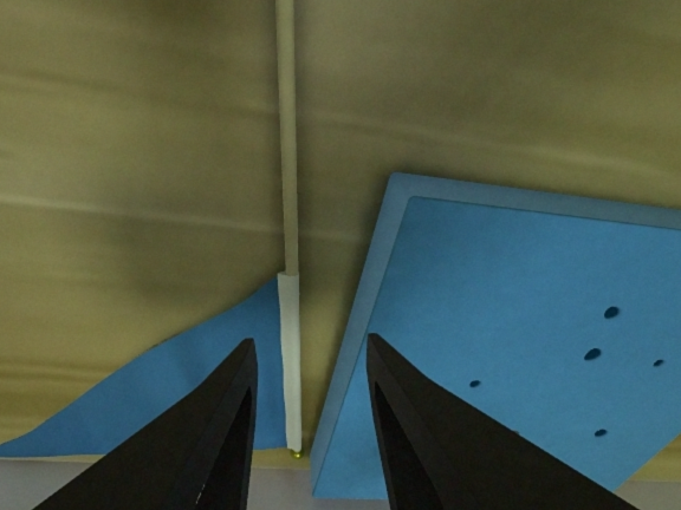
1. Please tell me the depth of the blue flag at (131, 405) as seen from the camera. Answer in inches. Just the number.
7.7
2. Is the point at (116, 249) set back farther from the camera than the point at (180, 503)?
Yes.
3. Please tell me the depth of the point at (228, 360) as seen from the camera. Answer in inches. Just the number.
3.6
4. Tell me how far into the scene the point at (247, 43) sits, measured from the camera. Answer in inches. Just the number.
4.8
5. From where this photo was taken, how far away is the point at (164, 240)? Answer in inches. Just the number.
6.0
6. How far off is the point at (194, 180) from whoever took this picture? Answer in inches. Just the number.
5.6
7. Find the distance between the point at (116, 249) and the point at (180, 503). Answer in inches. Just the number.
5.1
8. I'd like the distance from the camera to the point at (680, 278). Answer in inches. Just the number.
6.3
